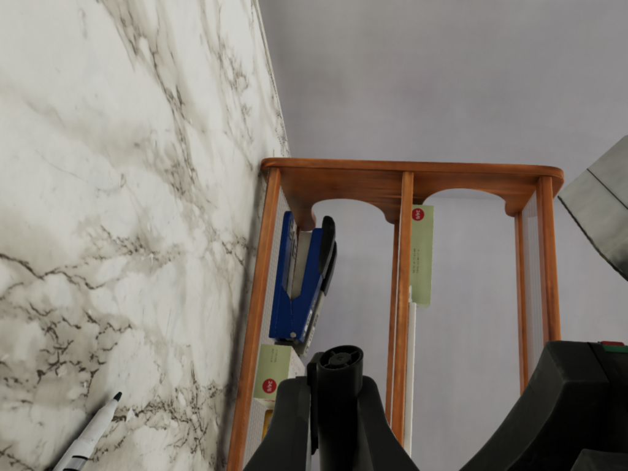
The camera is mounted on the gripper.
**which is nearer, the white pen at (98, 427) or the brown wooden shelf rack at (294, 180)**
The white pen.

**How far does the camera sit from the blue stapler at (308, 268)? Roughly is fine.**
Around 59 cm.

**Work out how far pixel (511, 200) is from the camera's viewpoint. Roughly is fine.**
Around 57 cm.

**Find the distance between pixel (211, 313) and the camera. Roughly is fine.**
Around 44 cm.

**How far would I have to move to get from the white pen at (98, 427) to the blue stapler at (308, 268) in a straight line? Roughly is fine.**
Around 36 cm.

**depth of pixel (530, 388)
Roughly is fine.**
Around 16 cm.

